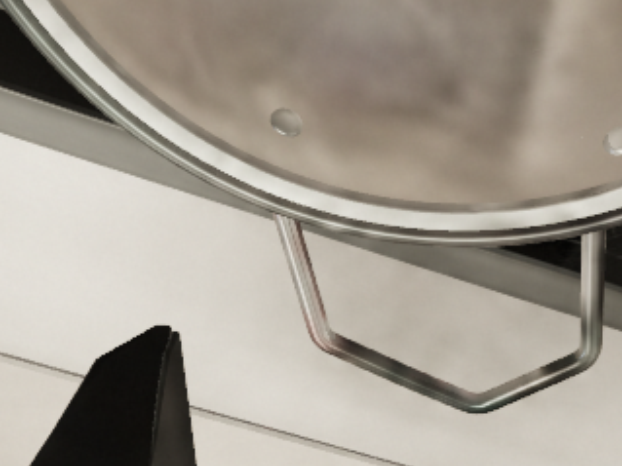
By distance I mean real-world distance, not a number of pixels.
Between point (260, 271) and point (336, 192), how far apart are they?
0.167 feet

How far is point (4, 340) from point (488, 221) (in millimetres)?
90

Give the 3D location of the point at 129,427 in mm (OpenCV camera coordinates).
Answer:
(-18, 19, 110)

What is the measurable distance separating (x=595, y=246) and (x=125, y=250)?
73 millimetres

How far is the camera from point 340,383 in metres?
0.179

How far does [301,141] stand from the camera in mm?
121

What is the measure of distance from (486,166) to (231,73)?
3.0 centimetres

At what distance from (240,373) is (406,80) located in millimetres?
68

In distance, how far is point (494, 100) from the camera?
0.415ft

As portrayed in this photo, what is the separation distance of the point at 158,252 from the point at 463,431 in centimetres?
5.9

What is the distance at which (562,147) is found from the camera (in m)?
0.122

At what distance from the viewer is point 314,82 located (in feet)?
0.412

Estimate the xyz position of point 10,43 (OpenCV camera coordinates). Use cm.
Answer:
(-3.8, -2.4, 14.4)

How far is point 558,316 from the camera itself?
6.65 inches

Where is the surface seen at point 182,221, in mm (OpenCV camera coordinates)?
(-18, -2, 163)

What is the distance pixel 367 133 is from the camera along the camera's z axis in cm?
12.4

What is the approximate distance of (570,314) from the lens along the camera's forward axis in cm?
16.4

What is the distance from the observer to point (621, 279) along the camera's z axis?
15.9 centimetres
